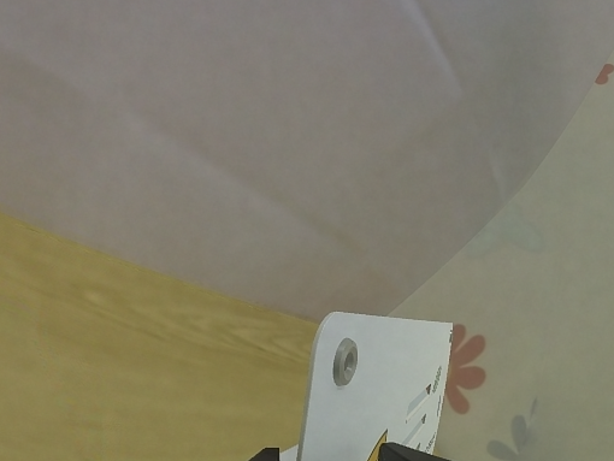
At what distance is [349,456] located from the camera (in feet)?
0.20

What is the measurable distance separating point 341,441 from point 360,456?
0.055 ft

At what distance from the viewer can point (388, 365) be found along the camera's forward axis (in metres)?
0.08

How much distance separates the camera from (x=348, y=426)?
6.1 cm

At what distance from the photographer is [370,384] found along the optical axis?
0.07 m

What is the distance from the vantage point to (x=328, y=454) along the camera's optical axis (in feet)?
0.17

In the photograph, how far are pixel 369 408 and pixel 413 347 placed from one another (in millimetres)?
43

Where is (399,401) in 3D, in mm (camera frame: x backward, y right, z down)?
(-95, 29, 52)

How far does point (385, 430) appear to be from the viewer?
0.279ft

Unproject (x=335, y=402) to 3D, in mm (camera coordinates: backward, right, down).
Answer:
(-55, 5, 30)

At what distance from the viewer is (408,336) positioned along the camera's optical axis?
101 millimetres

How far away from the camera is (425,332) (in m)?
0.13

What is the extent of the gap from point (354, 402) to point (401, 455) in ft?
0.06

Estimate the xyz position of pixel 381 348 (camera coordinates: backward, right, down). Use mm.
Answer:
(-76, 17, 27)

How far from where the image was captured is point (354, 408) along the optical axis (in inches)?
2.48
